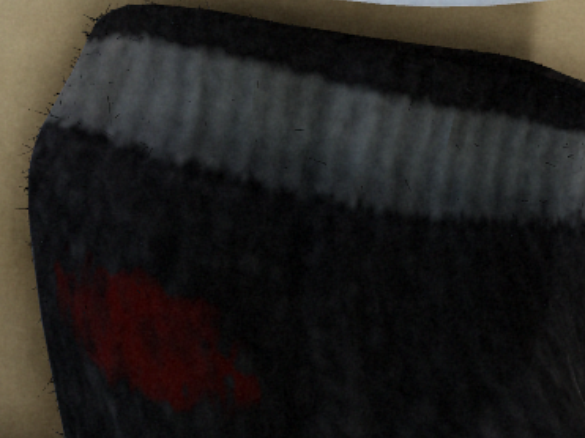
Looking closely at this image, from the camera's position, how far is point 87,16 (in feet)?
0.60

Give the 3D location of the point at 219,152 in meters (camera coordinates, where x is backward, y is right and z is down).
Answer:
(-0.175, -0.009, -0.008)

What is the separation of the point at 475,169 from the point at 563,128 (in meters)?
0.01

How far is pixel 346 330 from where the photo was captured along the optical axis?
0.18m

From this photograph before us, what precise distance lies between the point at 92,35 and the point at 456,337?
2.25 inches

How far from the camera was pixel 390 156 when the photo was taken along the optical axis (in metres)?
0.18

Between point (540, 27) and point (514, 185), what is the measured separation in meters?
0.03

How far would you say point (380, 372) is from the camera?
0.18m

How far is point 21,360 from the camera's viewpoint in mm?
195

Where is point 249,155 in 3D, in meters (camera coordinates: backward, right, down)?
(-0.176, -0.005, -0.008)

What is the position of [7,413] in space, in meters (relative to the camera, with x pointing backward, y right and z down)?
(-0.195, -0.038, 0.026)

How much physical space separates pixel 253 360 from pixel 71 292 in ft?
0.08

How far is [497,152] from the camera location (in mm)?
183

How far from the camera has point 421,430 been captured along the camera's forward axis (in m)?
0.18

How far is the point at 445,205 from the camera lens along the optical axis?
7.13 inches

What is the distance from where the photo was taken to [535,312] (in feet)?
0.60
